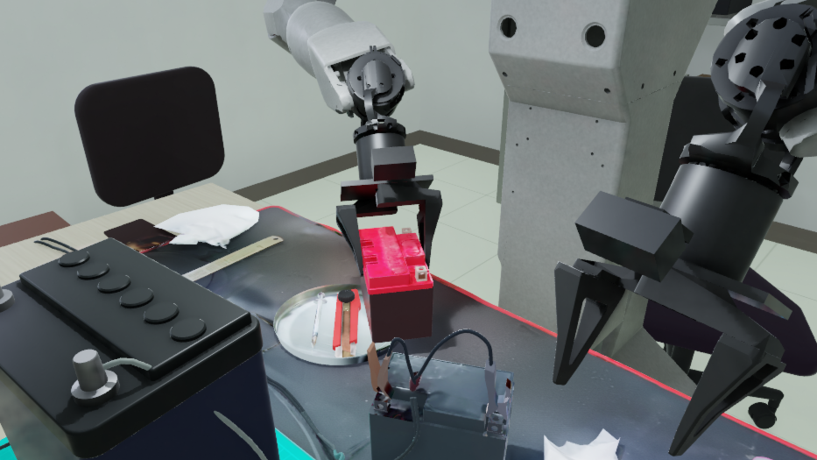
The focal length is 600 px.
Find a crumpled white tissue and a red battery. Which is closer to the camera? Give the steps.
Crumpled white tissue: at (207, 222), depth ≈ 95.3 cm
Red battery: at (386, 317), depth ≈ 63.6 cm
Comparison: 63.6 < 95.3
Closer to the camera: red battery
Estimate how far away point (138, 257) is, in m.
0.460
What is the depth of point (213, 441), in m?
0.387
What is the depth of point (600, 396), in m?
0.604
